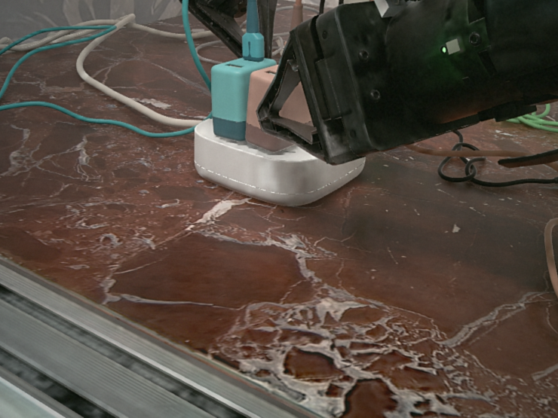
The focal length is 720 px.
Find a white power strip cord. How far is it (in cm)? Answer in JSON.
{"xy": [124, 99], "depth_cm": 59.7}
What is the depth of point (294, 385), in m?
0.296
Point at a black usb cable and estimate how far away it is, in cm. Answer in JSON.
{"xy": [473, 175], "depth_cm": 48.7}
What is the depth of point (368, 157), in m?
0.522
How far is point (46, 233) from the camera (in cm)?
40.2
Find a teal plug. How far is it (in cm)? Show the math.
Position in the image: (231, 123)
Opposite edges: (215, 135), (259, 28)
Apparent span = sqrt((259 - 215)**2 + (135 - 28)**2) = 116 px
True span ~ 7.3 cm
Distance = focal length * true span / apparent span = 720 * 7.3 / 116 = 45.3 cm
